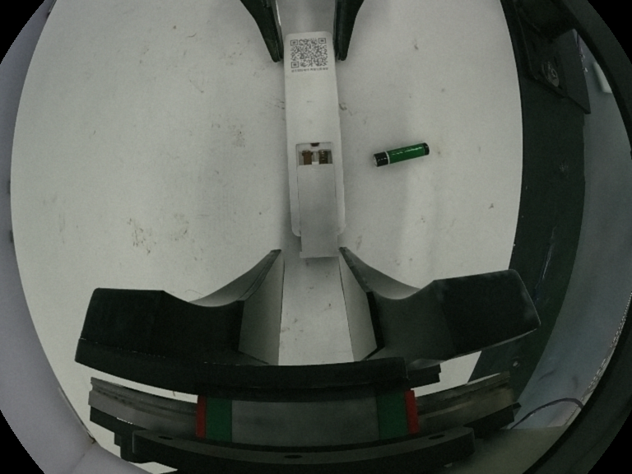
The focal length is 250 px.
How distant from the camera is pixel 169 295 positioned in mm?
39

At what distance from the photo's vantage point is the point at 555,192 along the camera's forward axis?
0.571ft

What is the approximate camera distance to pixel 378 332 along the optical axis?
0.071 m

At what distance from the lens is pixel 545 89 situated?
0.486ft

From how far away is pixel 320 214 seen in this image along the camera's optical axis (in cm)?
16.0

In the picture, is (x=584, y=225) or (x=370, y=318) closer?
(x=370, y=318)

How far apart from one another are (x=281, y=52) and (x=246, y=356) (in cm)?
18.0

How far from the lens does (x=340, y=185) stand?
0.156 metres

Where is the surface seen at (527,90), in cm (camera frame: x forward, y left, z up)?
(15.5, -21.4, 14.9)

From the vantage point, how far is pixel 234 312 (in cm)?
7.1

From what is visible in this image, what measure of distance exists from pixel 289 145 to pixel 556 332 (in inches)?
15.98

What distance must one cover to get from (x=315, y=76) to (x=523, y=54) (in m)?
0.229

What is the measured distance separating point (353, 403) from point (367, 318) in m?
0.055

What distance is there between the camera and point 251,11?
0.101m

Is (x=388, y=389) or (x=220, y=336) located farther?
(x=220, y=336)

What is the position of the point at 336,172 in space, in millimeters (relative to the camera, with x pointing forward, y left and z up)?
(155, -13, 41)

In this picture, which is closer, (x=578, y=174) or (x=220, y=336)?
(x=220, y=336)
